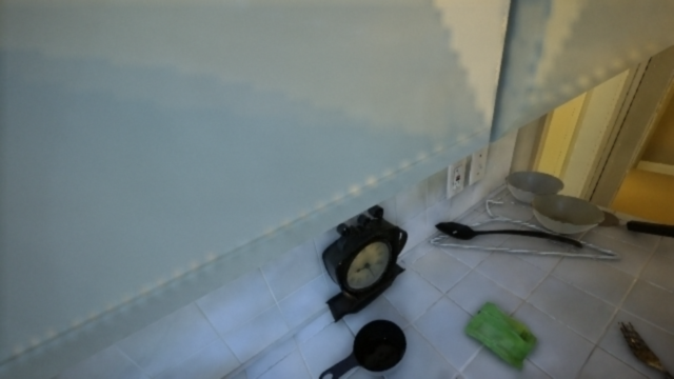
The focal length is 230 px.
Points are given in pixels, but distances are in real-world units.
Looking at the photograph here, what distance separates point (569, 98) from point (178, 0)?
17.8 centimetres

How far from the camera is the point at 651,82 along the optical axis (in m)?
1.342

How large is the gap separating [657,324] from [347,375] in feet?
1.896

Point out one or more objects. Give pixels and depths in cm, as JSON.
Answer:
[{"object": "black clock", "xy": [376, 242], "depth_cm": 50.6}, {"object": "black pot", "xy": [384, 356], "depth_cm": 45.8}, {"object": "black serving spoon", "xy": [448, 230], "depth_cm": 70.6}, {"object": "bowl", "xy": [559, 214], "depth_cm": 68.7}, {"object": "white clothes hanger", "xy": [493, 248], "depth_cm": 62.8}, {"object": "green packet", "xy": [486, 328], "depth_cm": 45.5}]

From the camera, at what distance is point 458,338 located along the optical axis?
46.4 centimetres

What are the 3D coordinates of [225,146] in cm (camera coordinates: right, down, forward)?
(-2.0, -0.8, 4.3)

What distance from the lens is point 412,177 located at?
0.079m

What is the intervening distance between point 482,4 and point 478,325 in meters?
0.570

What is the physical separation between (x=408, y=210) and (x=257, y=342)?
1.496ft

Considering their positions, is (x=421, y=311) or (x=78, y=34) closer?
(x=78, y=34)

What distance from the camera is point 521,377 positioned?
1.302ft

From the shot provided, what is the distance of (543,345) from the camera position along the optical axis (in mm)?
429

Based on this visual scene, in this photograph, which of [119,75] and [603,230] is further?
[603,230]

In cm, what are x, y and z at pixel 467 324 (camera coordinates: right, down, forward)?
(26.9, 28.0, 48.3)

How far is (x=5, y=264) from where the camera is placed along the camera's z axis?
0.109ft

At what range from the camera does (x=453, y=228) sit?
27.93 inches

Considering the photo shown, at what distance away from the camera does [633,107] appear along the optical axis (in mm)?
1429
